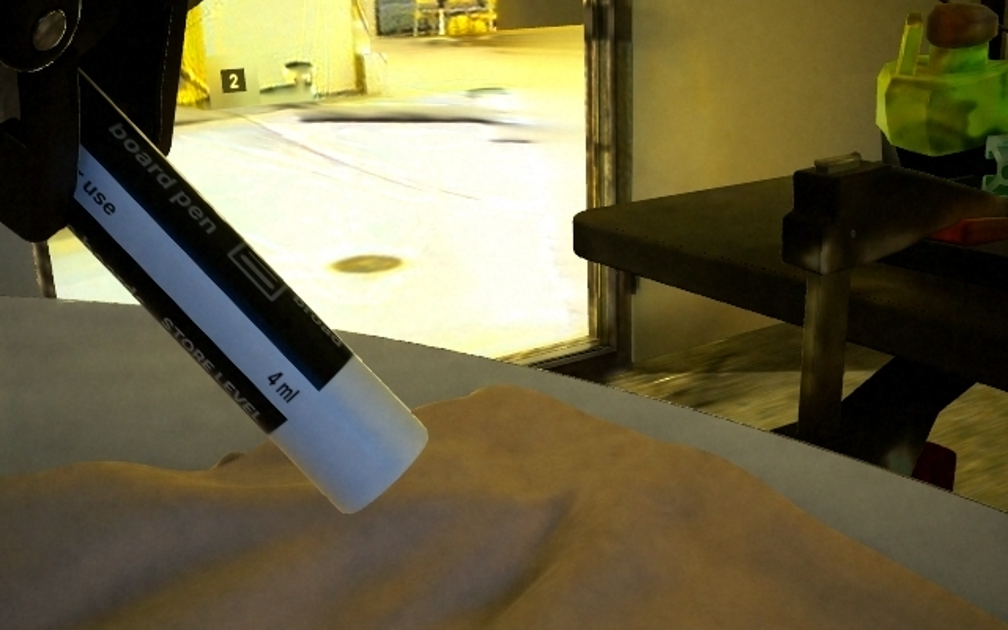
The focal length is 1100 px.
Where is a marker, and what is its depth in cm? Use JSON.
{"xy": [107, 211], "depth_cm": 15.6}
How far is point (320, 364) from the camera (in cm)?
16.3
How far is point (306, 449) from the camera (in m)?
0.16
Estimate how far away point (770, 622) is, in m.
0.22
